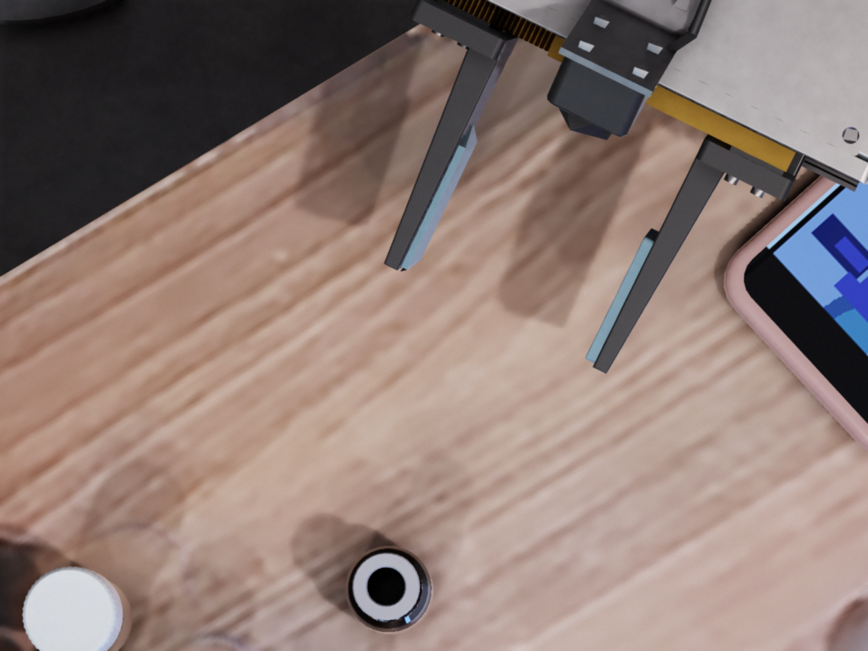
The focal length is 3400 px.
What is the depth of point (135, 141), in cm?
135.2
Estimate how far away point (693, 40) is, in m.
0.927
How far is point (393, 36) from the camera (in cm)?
135.5
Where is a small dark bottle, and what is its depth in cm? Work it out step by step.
Location: (398, 590)
Opposite edges: (358, 558), (421, 621)
Size in pixels = sqrt((421 - 358)^2 + (621 - 558)^2) = 89 px
Physical size: about 2.7 cm
Distance from the camera = focal length * physical size / size in pixels = 3400 * 2.7 / 89 = 103.1 cm
